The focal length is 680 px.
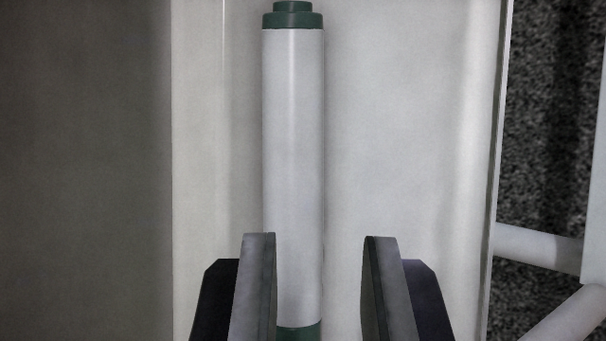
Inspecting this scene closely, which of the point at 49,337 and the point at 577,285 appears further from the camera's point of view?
the point at 577,285

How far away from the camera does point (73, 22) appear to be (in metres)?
0.48

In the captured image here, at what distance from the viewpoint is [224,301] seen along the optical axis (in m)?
0.12

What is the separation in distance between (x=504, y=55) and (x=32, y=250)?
0.41m

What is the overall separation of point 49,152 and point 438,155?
1.207 feet

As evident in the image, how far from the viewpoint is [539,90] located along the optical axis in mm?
823

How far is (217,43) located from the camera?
191 mm

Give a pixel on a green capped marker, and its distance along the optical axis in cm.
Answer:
[291, 36], 18.8 cm

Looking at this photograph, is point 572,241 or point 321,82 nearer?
point 321,82

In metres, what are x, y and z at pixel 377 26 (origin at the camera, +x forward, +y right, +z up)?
(0.189, 0.021, 0.040)

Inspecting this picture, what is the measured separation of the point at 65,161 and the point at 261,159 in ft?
1.06

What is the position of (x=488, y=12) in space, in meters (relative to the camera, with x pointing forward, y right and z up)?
(0.168, 0.046, 0.039)

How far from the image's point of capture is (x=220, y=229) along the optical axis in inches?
7.91

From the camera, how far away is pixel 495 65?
0.17 meters

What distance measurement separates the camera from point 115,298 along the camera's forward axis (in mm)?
542

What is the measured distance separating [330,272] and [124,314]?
1.258 ft

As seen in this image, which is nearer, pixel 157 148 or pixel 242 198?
pixel 242 198

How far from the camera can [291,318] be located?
203mm
